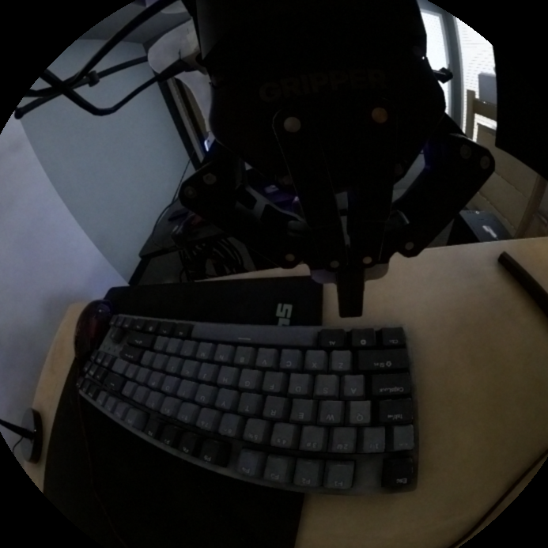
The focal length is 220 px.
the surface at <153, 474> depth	12.3 cm
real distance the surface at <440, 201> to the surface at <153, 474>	28.8 cm
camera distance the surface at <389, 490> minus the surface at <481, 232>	-49.3 cm
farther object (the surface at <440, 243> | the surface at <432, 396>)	the surface at <440, 243>
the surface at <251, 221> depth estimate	8.3 cm
